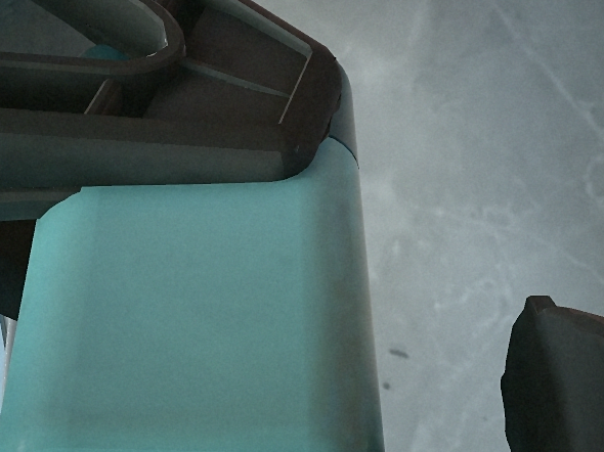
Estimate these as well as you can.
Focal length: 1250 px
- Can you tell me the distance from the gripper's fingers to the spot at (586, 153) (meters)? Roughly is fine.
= 0.24
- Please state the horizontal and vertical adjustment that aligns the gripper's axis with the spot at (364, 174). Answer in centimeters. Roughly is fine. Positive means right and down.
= [4, 7]
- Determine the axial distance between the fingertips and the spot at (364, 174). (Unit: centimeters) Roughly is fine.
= 24
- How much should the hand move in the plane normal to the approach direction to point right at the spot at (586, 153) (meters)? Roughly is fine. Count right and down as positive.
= [0.10, 0.05]
